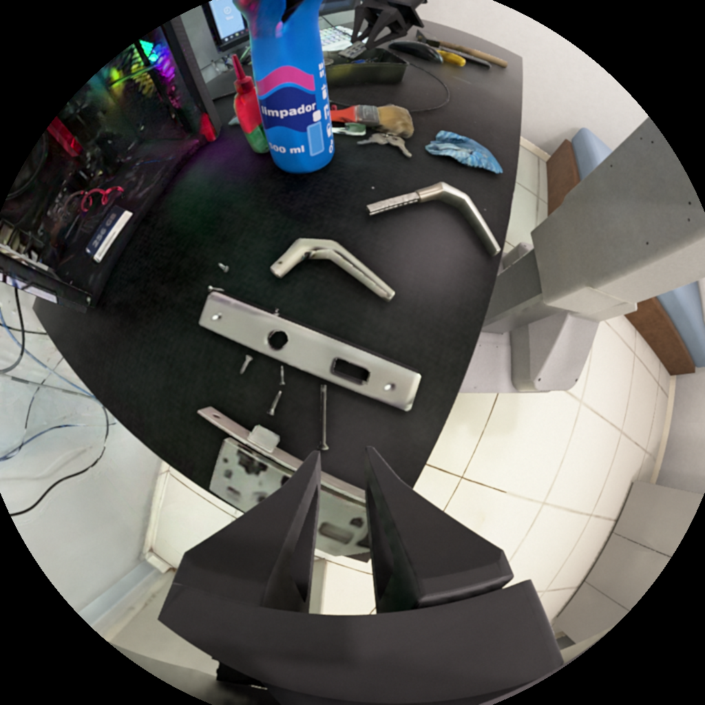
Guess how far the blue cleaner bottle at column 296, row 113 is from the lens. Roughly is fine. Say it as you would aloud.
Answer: Fifteen centimetres.
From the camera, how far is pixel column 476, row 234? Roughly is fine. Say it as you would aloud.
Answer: Twenty-two centimetres.
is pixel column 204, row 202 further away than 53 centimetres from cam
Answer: No.
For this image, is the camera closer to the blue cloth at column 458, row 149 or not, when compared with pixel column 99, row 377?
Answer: No.
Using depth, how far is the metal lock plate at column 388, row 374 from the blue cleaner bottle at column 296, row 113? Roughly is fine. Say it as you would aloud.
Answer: Twenty-three centimetres.
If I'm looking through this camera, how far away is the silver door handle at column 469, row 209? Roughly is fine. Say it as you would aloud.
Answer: Twenty-one centimetres.
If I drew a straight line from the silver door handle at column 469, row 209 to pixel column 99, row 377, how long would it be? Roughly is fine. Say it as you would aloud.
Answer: Forty-two centimetres.
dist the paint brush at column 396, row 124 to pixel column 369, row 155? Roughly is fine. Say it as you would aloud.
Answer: Seven centimetres.
